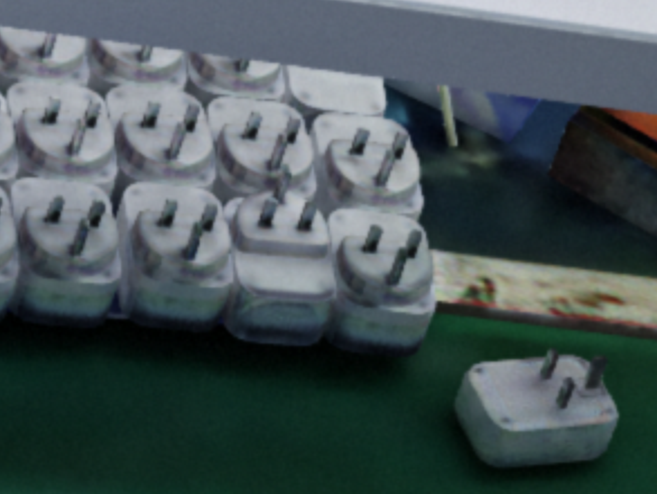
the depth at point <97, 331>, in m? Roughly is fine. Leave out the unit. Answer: 3.4
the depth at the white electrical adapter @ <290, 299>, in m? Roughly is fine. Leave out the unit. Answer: 3.4
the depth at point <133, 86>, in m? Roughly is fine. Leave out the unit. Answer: 3.5
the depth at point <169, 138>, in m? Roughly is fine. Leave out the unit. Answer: 3.4
